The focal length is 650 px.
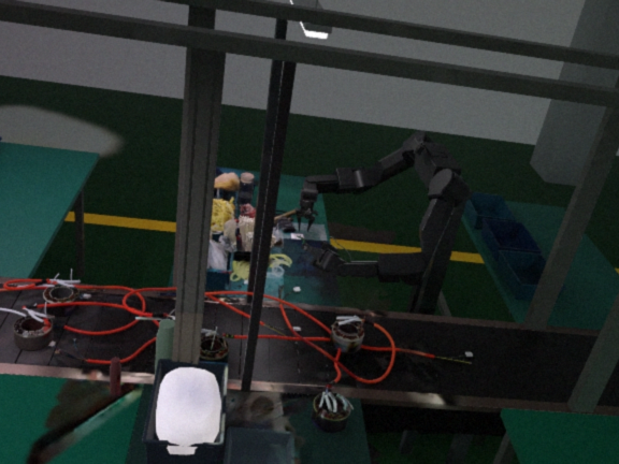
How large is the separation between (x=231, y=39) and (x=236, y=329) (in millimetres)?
1163

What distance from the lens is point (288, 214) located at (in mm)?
3166

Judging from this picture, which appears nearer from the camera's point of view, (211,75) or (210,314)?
(211,75)

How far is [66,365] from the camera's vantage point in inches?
82.41

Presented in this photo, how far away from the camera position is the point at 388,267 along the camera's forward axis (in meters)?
2.35

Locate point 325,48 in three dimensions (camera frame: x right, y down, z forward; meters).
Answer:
(0.038, -0.447, 1.589)

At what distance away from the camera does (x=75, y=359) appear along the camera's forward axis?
2.12m

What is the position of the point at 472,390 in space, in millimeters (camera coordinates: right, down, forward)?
(573, 558, 2277)

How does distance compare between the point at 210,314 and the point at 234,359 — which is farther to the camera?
the point at 210,314

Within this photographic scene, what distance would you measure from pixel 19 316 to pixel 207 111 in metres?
1.15

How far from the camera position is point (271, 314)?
248.8 centimetres

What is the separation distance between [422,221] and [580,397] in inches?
32.49

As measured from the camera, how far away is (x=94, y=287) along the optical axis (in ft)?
8.03

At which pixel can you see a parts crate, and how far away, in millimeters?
(492, 203), 3601 millimeters

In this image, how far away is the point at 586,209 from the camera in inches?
93.99

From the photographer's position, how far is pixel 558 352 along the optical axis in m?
2.55

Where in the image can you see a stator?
(354,345)

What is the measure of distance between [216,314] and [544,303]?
4.263 ft

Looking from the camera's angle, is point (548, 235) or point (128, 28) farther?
point (548, 235)
